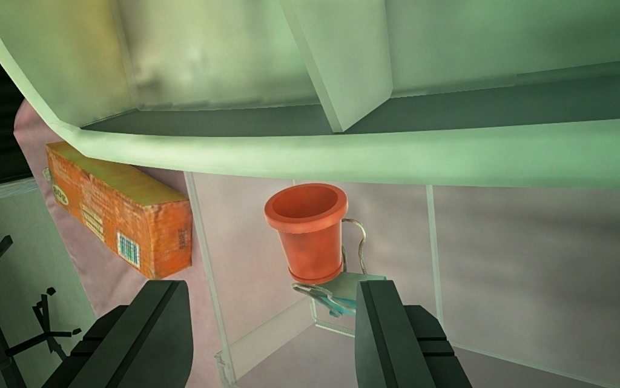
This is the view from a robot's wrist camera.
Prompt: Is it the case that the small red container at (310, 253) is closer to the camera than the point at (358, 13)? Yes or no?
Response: No

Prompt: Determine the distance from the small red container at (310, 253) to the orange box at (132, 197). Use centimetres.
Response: About 34.8 centimetres

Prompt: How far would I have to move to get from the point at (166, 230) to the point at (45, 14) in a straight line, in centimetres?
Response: About 36.9 centimetres

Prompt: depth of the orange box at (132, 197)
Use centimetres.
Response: About 45.4 centimetres

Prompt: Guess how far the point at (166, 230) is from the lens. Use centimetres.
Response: About 46.1 centimetres

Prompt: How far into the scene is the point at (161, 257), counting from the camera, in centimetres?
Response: About 46.7 centimetres

